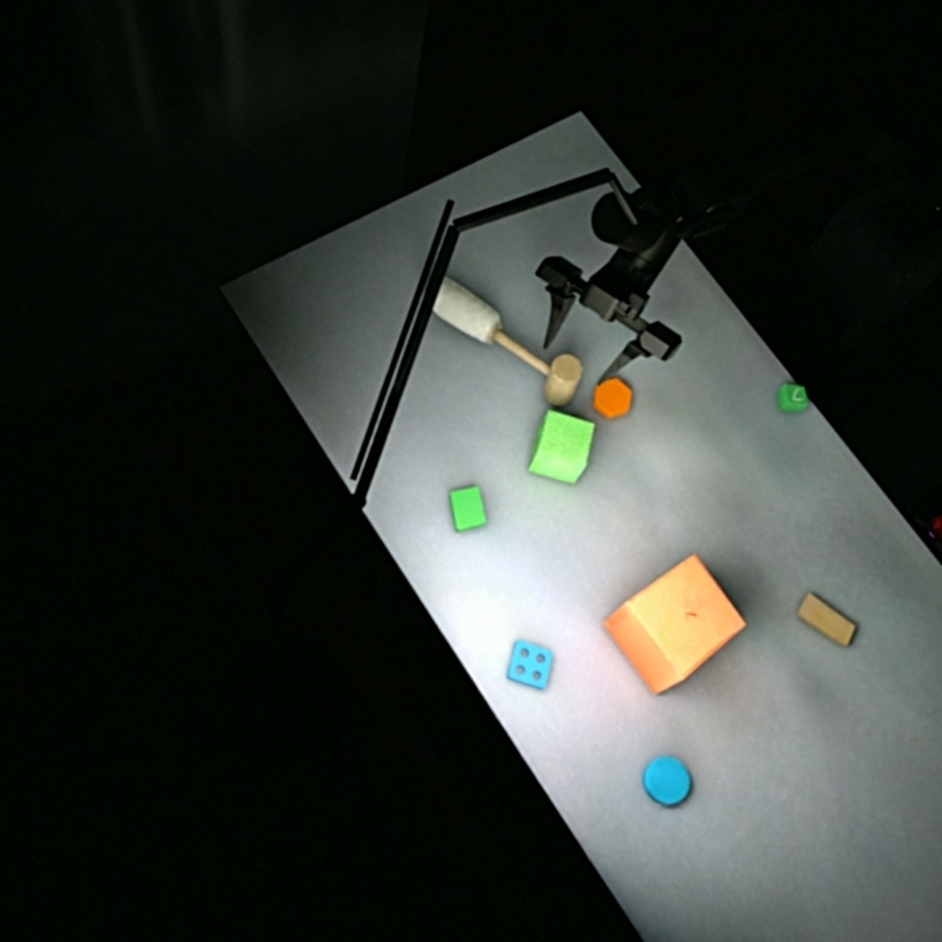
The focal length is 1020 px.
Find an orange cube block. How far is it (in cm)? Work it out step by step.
Location: (679, 647)
Edges: (628, 659), (721, 592)
Apparent size = sqrt((721 - 628)^2 + (659 - 592)^2) = 115 px
True size: about 13.6 cm
Distance = focal length * true size / apparent size = 1020 * 13.6 / 115 = 120.6 cm
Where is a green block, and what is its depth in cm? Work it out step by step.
Location: (465, 511)
Edges: (463, 489), (471, 528)
Apparent size = sqrt((471 - 463)^2 + (528 - 489)^2) = 40 px
True size: about 4.9 cm
Distance = focal length * true size / apparent size = 1020 * 4.9 / 40 = 125.0 cm
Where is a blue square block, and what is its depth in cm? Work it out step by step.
Location: (530, 666)
Edges: (525, 684), (535, 645)
Apparent size = sqrt((535 - 525)^2 + (684 - 645)^2) = 40 px
True size: about 4.6 cm
Distance = focal length * true size / apparent size = 1020 * 4.6 / 40 = 117.3 cm
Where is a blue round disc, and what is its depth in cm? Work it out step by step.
Location: (666, 784)
Edges: (666, 756), (666, 804)
Apparent size = 804 - 756 = 48 px
True size: about 5.2 cm
Distance = focal length * true size / apparent size = 1020 * 5.2 / 48 = 110.5 cm
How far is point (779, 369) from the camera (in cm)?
138.2
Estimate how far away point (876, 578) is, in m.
1.285
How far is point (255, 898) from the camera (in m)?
1.549
